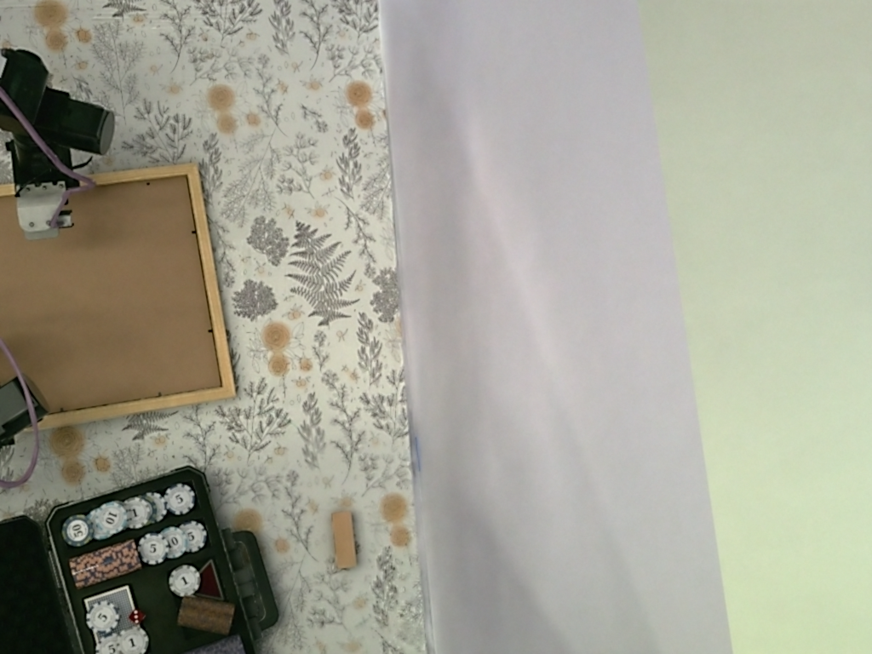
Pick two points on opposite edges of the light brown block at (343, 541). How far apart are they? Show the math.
Physical size ≈ 7.6 cm
Opposite edges: (340, 511), (346, 567)
Apparent size = √((346 - 340)² + (567 - 511)²) = 56 px
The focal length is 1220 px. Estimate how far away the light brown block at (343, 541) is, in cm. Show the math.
Distance from the camera = focal length · physical size / apparent size = 1220 · 7.6 / 56 = 165.6 cm
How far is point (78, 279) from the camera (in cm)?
166.9
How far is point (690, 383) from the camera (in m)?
0.842
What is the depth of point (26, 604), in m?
1.511
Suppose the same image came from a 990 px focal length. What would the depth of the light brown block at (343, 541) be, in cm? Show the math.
Distance from the camera = focal length · physical size / apparent size = 990 · 7.6 / 56 = 134.4 cm
